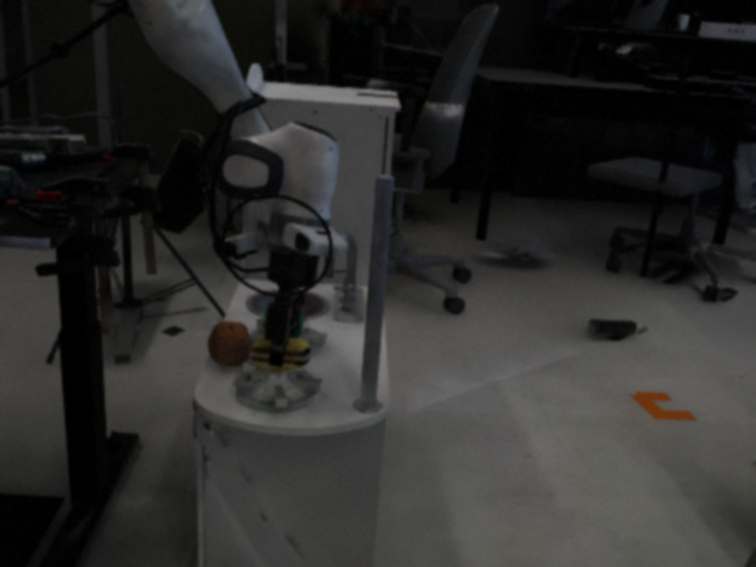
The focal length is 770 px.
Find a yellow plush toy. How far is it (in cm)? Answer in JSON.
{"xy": [260, 359], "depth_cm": 114.7}
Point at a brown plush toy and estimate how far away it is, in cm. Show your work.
Position in the image: (235, 338)
Endpoints: (229, 321), (229, 365)
Span in the image = 365 - 321 = 44 px
Actual span: about 7.4 cm
Depth = focal length * actual span / span in the image = 770 * 7.4 / 44 = 129.5 cm
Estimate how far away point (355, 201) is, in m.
1.58
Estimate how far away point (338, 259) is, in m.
1.62
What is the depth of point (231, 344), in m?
1.24
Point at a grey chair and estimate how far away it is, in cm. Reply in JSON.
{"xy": [440, 142], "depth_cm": 267.9}
